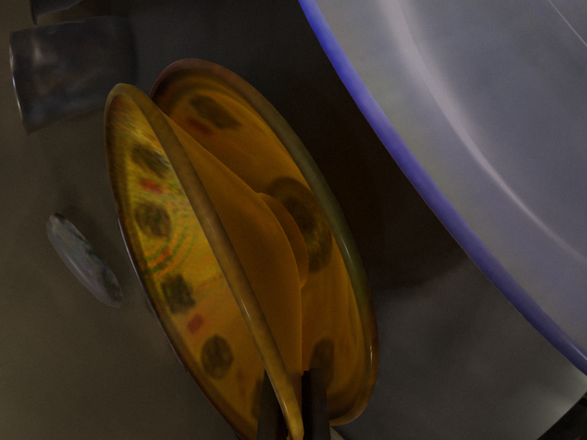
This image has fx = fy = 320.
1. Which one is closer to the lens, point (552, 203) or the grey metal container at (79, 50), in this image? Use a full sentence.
Of point (552, 203) and the grey metal container at (79, 50), the camera is closer to point (552, 203).
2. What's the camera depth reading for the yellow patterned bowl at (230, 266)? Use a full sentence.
The yellow patterned bowl at (230, 266) has a depth from the camera of 69 mm.
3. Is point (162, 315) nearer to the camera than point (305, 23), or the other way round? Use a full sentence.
Between point (305, 23) and point (162, 315), the lens is nearest to point (305, 23).
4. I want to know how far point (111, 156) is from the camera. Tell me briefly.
Point (111, 156) has a depth from the camera of 181 mm.
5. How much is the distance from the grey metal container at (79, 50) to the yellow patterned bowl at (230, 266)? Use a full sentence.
Taking depth into account, the grey metal container at (79, 50) and the yellow patterned bowl at (230, 266) are 442 mm apart.
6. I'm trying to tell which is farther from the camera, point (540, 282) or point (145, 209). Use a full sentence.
In terms of distance to the camera, between point (540, 282) and point (145, 209) the larger belongs to point (145, 209).
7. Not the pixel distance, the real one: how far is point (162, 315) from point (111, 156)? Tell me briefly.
The Euclidean distance from point (162, 315) to point (111, 156) measures 131 mm.
